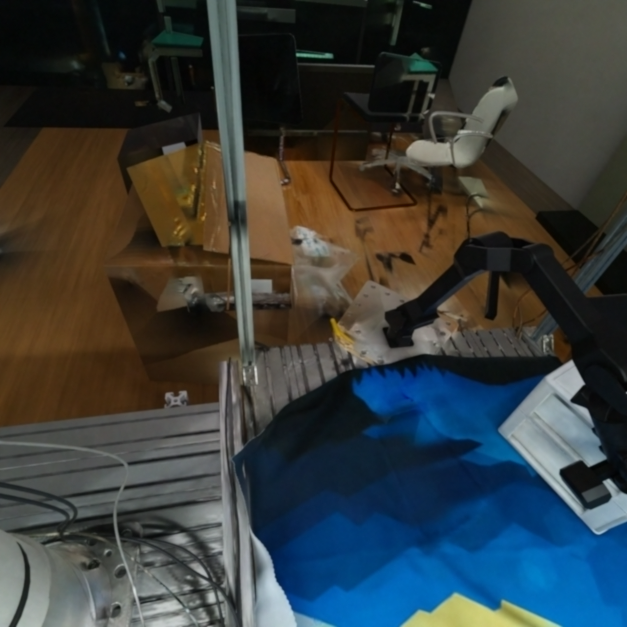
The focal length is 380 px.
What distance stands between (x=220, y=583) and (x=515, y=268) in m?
0.631

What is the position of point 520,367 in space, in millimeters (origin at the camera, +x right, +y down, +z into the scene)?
(518, 134, 959)

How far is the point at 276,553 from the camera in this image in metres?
0.640

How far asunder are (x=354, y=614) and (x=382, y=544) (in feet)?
0.364

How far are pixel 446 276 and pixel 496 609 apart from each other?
549 mm

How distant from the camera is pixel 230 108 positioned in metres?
0.492

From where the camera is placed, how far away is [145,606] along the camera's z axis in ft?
1.721

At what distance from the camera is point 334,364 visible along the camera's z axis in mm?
930

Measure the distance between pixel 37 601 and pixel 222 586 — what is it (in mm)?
247

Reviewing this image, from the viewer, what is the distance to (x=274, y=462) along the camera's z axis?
28.76 inches

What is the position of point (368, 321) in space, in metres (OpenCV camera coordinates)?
(0.144, 0.020, 1.002)

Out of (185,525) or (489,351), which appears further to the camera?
(489,351)

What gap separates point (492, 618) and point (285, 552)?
33.6 centimetres

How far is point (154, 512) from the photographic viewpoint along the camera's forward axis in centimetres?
60.5

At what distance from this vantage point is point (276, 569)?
2.048ft

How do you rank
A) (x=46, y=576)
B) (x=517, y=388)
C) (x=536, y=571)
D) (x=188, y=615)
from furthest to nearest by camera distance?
(x=517, y=388)
(x=536, y=571)
(x=188, y=615)
(x=46, y=576)

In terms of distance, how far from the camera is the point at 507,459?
2.588 feet

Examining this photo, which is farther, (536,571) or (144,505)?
(536,571)

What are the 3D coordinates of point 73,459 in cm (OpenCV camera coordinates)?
(-40.6, 24.7, 65.1)

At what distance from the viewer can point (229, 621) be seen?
20.53 inches

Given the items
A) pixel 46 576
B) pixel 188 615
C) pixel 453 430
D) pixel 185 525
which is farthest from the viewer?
pixel 453 430

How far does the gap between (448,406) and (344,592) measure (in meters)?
0.428

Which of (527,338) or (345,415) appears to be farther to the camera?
(527,338)
